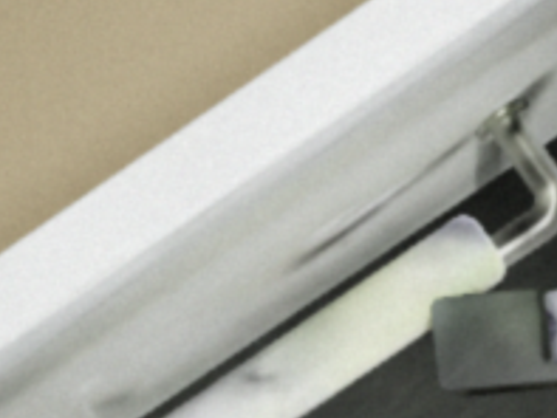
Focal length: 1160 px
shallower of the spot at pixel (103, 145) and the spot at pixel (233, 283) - The spot at pixel (233, 283).
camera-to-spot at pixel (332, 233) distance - 30.3 cm.
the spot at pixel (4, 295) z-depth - 24.0 cm.
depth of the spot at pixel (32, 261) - 24.0 cm.
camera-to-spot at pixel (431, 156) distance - 29.4 cm.
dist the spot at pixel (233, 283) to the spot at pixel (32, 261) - 6.5 cm.
